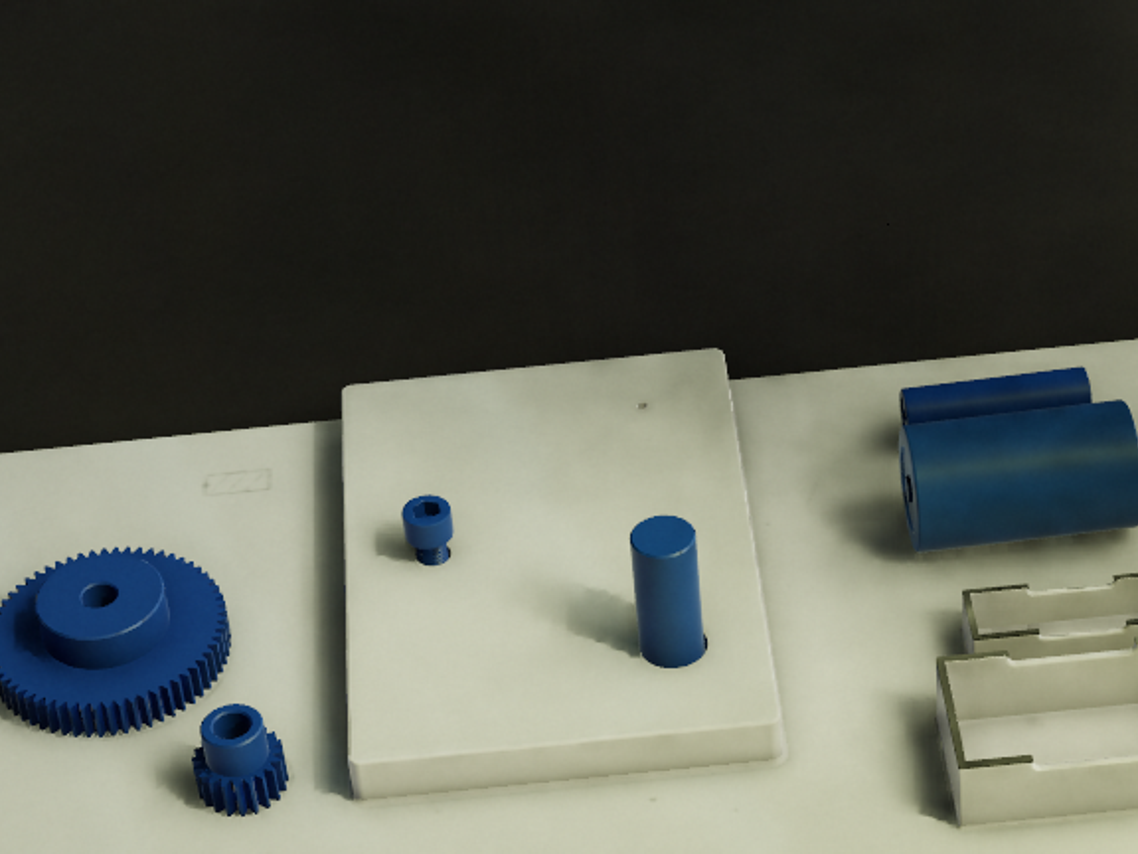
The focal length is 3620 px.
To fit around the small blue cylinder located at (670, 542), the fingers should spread 1.6 cm.
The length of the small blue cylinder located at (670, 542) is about 3.9 cm.
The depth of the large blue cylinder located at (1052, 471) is 91.5 cm.
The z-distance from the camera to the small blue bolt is 92.0 cm.
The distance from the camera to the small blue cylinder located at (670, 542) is 87.3 cm.
